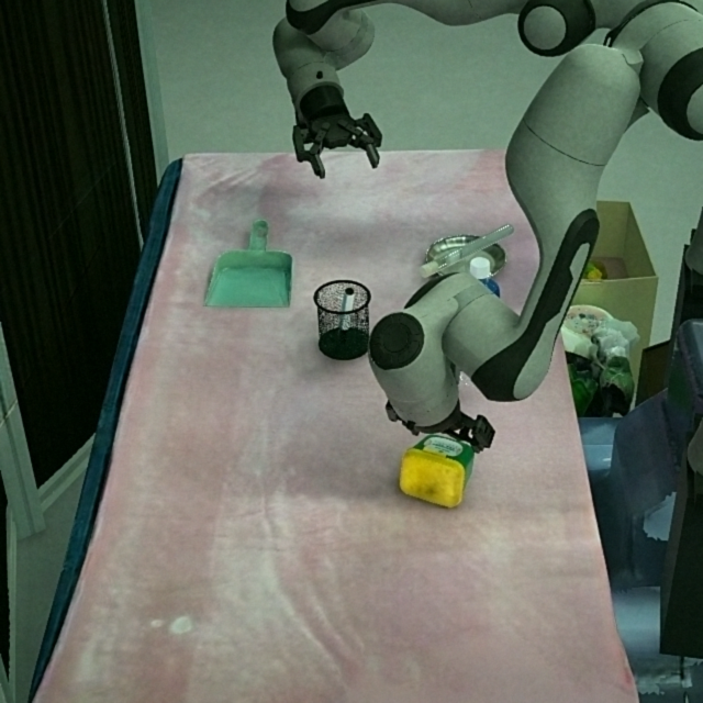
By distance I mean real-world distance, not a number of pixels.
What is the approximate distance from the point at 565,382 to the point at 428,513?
0.354m

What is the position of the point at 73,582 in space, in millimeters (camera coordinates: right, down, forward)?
(-366, 304, 1790)

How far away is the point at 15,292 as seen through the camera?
2.575m

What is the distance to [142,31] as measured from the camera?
3158mm

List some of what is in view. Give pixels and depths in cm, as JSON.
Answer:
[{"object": "clear capped tube", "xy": [505, 229], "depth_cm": 236.6}, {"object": "black pen holder", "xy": [360, 338], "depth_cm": 217.9}, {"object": "green dustpan", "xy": [252, 275], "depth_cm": 232.9}]

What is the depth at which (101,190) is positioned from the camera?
9.011 feet

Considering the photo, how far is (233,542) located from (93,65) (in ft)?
3.832

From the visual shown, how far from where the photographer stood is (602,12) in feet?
6.916

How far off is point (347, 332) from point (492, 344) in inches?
22.52

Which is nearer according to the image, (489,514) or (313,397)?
(489,514)

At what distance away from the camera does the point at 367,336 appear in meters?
2.143

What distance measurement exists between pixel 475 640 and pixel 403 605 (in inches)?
4.13

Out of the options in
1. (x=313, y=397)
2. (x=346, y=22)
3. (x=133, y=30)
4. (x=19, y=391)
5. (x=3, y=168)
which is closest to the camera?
(x=313, y=397)

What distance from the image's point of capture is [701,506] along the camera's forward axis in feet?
6.207

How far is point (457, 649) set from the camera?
1682 millimetres

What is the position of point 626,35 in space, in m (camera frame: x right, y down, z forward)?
(0.310, -0.356, 1.535)

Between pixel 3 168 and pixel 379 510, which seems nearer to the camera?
pixel 379 510

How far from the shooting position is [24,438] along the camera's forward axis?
2.732m
